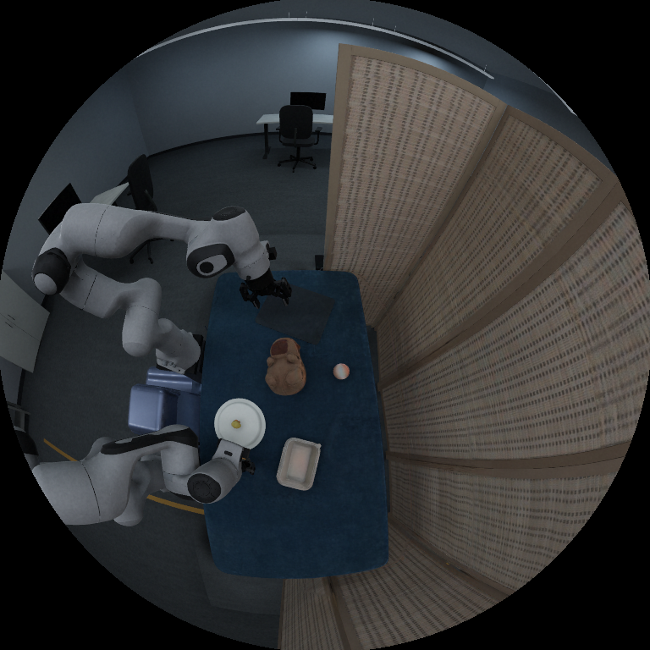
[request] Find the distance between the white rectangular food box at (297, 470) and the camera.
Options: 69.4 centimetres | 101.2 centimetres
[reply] 69.4 centimetres
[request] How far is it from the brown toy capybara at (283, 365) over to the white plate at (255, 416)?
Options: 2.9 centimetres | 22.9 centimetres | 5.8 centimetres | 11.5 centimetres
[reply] 22.9 centimetres
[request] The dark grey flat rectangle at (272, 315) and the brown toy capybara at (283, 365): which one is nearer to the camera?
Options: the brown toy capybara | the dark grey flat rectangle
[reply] the brown toy capybara
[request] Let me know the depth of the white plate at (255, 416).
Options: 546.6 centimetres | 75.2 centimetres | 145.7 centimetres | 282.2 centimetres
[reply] 75.2 centimetres
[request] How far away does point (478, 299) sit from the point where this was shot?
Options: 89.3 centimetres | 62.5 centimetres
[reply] 62.5 centimetres
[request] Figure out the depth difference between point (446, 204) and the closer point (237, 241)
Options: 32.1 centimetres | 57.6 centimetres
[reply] 32.1 centimetres
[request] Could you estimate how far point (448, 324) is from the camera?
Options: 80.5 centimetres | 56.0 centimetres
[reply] 80.5 centimetres
